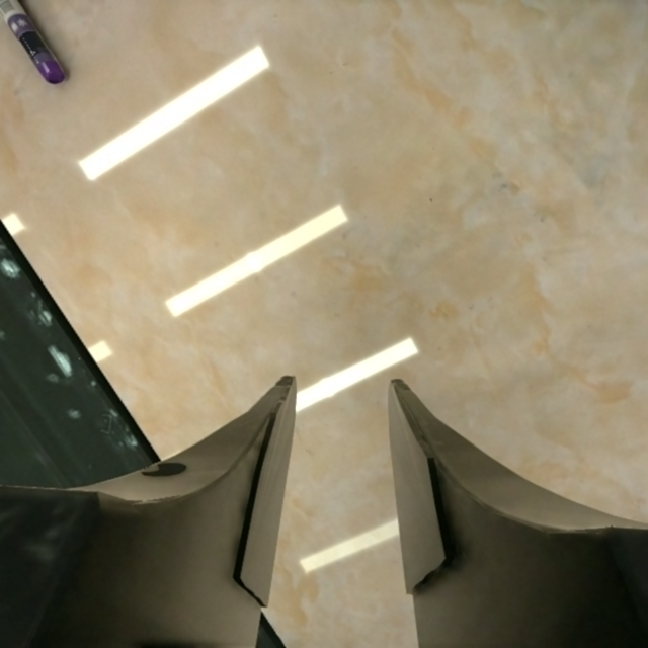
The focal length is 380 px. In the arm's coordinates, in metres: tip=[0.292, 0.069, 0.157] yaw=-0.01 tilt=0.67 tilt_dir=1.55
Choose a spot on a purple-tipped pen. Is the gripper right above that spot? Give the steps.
Purple-tipped pen: pixel (10, 13)
Spot straight below the gripper: (342, 321)
Offset right in the image ≈ -0.171 m
Offset up in the image ≈ 0.154 m
Image right, in the arm's axes = (cos(yaw), sin(yaw)) = (cos(-0.01), sin(-0.01)) = (1.000, -0.010)
Image up, in the arm's axes = (-sin(yaw), cos(yaw)) = (0.010, 1.000)
Move = offset right * image right + offset up * image up = -0.171 * (1.000, -0.010) + 0.154 * (0.010, 1.000) = (-0.169, 0.156) m
Target = tip + move = (0.292, 0.069) + (-0.169, 0.156) = (0.123, 0.225) m
Distance to move = sqrt((-0.169)^2 + 0.156^2) = 0.230 m
Lined up (within 0.02 m)? 0.230 >= 0.02, so no
